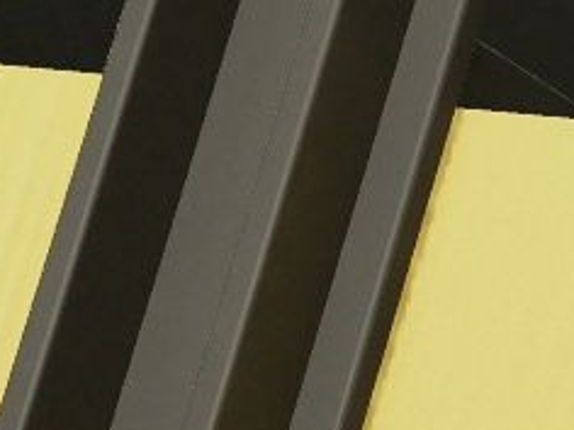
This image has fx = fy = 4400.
**In terms of depth, which comes first from the camera: point <81, 49> or point <115, 314>?**
point <115, 314>

**What is the depth value of point <203, 363> in cm?**
59.3

**What distance separates point <10, 423> from the camera in cm?**
60.9

**Can you tell how far point <139, 358> is from the camera in cm?**
62.2

**Tell me the distance between point <115, 314> and point <139, 358>. Measure in cm.**
0.7

